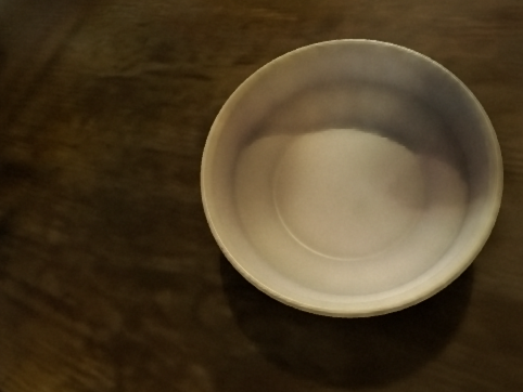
the small white bowl width (real): 9 centimetres
